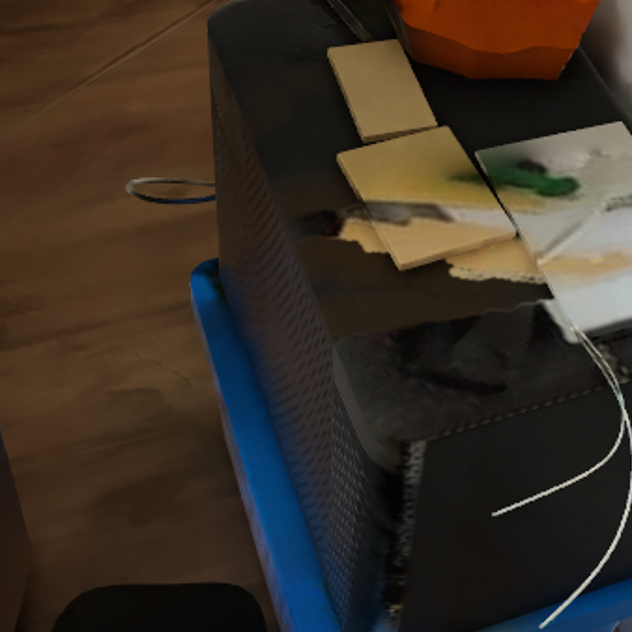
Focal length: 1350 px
Prompt: Guess how far the flat rectangular cards near (397, 195) is from the lens.
Response: From where the picture was taken, the flat rectangular cards near (397, 195) are about 37.7 in away.

Prompt: Depth reading at the white painted square near (593, 240)?
Response: From the viewpoint of this photo, the white painted square near (593, 240) is 37.0 in away.

Prompt: Which one is farther, camera-wise: point (432, 619) or point (356, 309)?
Response: Between point (356, 309) and point (432, 619), the one that lies farther from the camera is point (432, 619).

Prompt: Estimate the extra distance from the camera to point (98, 352) compared with point (548, 135).
Response: Subtracting the depth of point (548, 135) from that of point (98, 352) gives 20.9 in.

Prompt: distance from camera to point (434, 625)?
Response: The image puts point (434, 625) at a depth of 41.6 in.

Prompt: How far from the camera would you say point (154, 530) is?
Response: The distance from the camera to point (154, 530) is 55.3 in.

